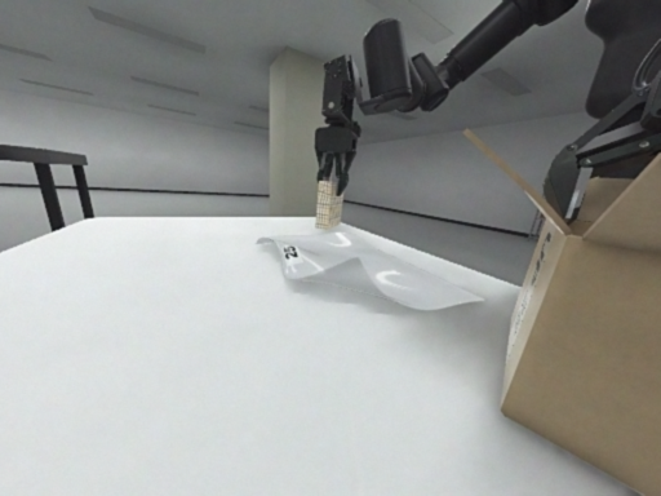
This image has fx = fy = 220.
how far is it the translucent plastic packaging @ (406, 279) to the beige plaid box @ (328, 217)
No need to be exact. Just about 25cm.
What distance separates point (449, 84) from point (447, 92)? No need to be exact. My estimate is 3cm.
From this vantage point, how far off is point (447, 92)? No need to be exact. It's roughly 58cm from the lens.
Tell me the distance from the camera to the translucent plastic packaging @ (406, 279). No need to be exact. The camera is 28cm from the translucent plastic packaging @ (406, 279).
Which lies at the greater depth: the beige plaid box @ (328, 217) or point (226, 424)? It's the beige plaid box @ (328, 217).
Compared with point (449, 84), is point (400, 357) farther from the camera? no
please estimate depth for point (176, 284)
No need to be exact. The depth is 23cm.
